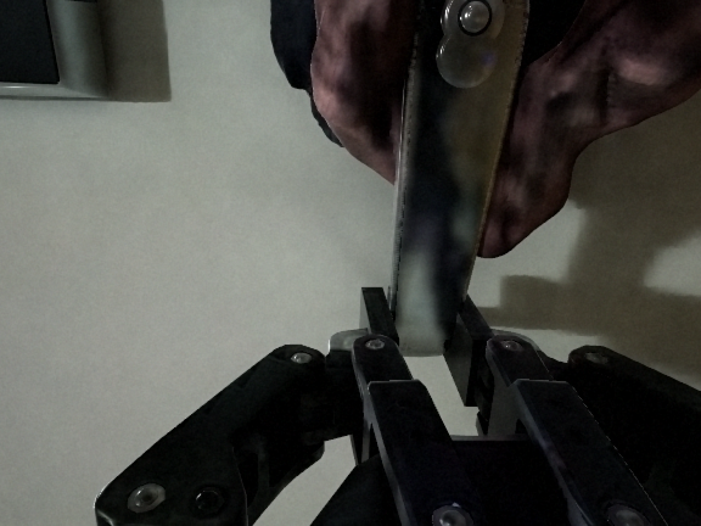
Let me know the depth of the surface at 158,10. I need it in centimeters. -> Around 16.5cm.
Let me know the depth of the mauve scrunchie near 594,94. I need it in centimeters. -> Around 12.3cm.
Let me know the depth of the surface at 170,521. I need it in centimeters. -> Around 7.4cm.
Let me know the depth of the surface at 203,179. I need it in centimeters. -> Around 19.0cm.
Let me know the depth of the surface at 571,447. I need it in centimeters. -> Around 8.6cm.
